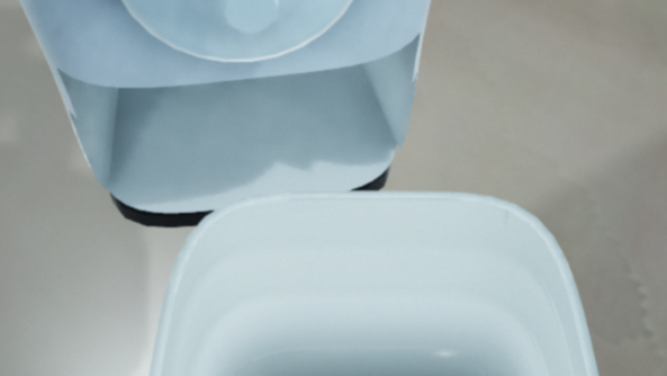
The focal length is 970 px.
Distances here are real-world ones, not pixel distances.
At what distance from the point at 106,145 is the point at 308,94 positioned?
0.113ft

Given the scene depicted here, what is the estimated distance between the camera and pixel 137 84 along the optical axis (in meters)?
0.118

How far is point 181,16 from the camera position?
0.091m

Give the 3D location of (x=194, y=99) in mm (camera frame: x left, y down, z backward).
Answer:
(23, -15, -163)

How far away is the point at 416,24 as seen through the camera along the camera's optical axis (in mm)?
123

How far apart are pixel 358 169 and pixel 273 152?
0.045 feet

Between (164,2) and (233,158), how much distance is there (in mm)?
64

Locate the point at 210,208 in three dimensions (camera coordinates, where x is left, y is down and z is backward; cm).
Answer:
(1.8, 0.3, -14.4)

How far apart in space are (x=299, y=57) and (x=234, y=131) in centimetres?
4.1

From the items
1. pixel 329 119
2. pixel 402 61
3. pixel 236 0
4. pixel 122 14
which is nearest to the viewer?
pixel 236 0

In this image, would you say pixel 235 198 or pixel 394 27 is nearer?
pixel 394 27

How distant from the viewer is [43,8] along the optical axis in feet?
0.370

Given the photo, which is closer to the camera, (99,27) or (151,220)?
(99,27)

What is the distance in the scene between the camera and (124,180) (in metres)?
0.149

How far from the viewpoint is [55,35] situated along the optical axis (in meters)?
0.115

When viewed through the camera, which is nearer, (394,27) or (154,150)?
(394,27)

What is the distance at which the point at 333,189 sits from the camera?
14.7 cm

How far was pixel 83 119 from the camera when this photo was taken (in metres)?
0.137

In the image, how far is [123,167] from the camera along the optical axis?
15.1 cm

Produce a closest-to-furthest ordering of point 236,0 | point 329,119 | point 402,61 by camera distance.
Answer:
1. point 236,0
2. point 402,61
3. point 329,119

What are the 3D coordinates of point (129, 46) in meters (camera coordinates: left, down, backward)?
(0.024, -0.016, -0.114)

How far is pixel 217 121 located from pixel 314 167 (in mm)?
19
